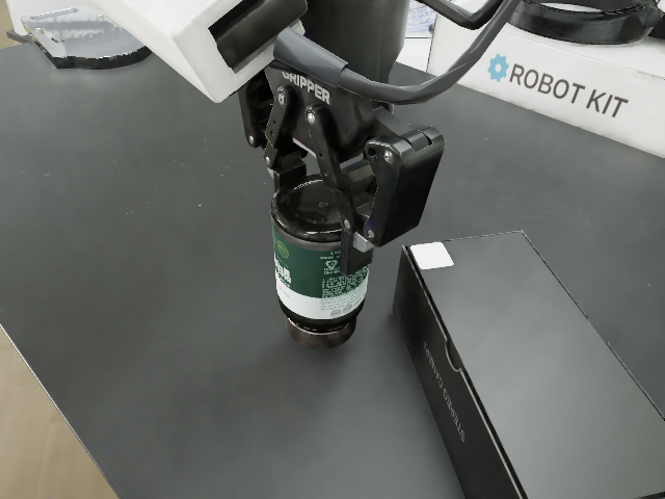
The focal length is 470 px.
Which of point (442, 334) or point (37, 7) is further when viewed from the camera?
point (37, 7)

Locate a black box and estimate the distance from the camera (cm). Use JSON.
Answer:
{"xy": [460, 404], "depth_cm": 28.7}

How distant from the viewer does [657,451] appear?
0.809 feet

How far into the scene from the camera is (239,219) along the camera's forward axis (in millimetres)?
496

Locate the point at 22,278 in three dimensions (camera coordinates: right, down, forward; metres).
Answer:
(-0.280, 0.026, 0.428)

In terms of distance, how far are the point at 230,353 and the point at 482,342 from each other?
193 millimetres

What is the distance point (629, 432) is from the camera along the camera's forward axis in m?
0.254

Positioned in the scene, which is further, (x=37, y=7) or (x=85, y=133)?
(x=37, y=7)

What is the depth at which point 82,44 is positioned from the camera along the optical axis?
78.7 cm

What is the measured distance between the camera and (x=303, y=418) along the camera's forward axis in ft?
1.106

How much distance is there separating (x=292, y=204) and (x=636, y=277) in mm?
358

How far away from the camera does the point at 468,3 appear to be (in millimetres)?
785

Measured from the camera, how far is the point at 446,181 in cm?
55.8

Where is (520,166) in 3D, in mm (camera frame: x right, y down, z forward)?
(232, -102, 586)

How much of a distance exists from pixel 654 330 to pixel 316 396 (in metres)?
0.294

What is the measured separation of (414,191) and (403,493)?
0.201 metres

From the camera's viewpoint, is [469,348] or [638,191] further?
[638,191]

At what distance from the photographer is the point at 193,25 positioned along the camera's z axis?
105mm
